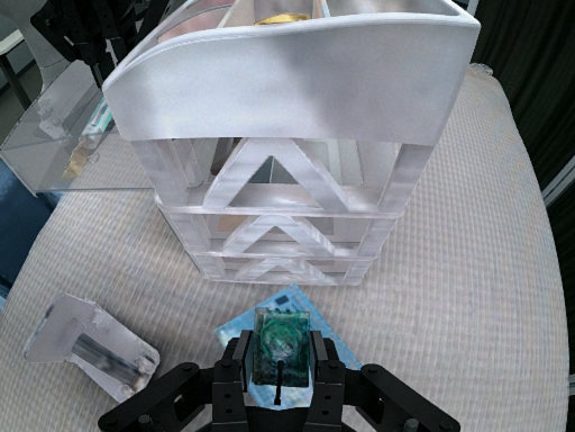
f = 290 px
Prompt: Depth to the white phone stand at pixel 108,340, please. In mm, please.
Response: Its depth is about 227 mm.

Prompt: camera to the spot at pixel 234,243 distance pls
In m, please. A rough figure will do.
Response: About 0.20 m.

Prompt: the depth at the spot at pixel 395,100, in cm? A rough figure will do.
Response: I'd say 10 cm.

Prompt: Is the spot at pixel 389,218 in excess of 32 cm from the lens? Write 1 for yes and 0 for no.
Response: 0

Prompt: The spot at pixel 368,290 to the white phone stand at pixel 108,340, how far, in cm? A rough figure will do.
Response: Estimated: 26 cm.

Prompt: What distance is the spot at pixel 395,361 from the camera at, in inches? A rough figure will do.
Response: Approximately 9 in.

